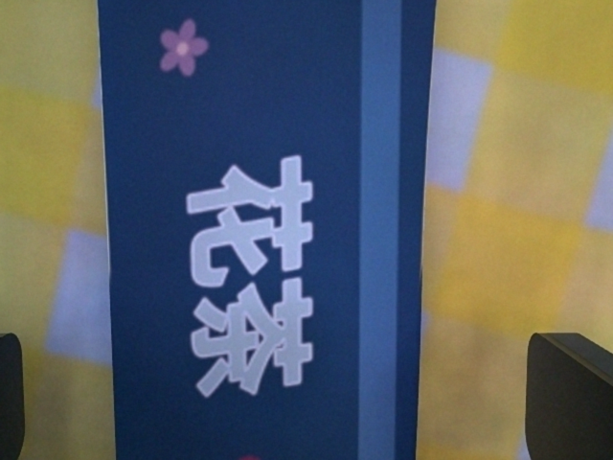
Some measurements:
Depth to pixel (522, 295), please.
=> That's 143 millimeters.
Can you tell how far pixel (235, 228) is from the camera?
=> That's 103 millimeters.
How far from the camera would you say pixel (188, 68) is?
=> Maybe 100 millimeters.
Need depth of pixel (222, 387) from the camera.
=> The depth is 106 millimeters.
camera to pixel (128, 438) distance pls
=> Roughly 108 millimeters from the viewpoint.
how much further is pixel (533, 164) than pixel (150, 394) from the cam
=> Just about 33 millimeters.
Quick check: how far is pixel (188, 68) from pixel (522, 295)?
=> The distance is about 88 millimeters.
